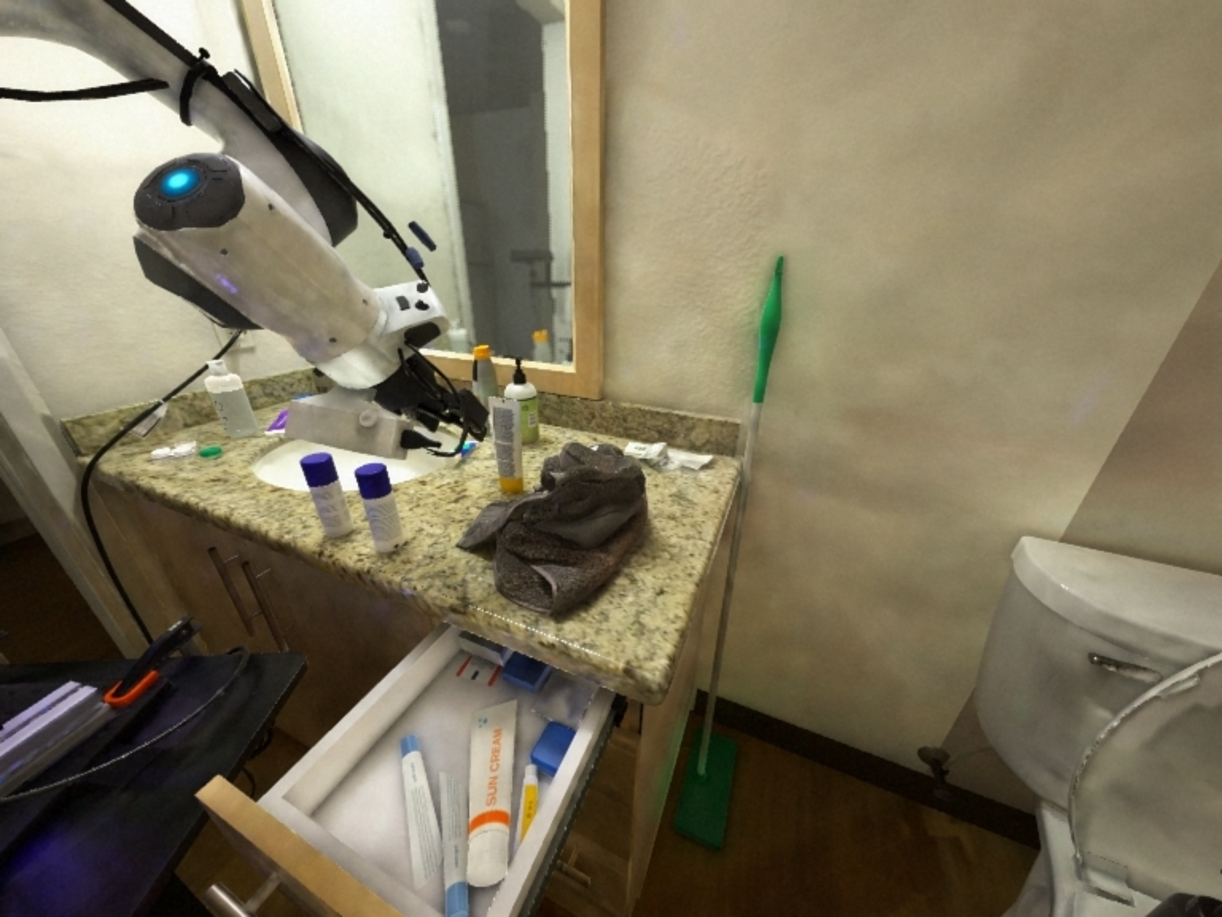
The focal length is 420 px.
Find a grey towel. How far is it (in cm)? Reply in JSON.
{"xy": [576, 511], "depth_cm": 52.5}
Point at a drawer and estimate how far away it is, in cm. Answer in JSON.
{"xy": [320, 814], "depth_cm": 40.3}
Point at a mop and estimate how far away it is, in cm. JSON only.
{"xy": [712, 790], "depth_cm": 102.8}
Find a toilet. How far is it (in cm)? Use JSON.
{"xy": [1163, 621], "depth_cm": 52.9}
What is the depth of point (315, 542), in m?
0.588
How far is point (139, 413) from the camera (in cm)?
87.6
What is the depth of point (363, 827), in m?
0.395
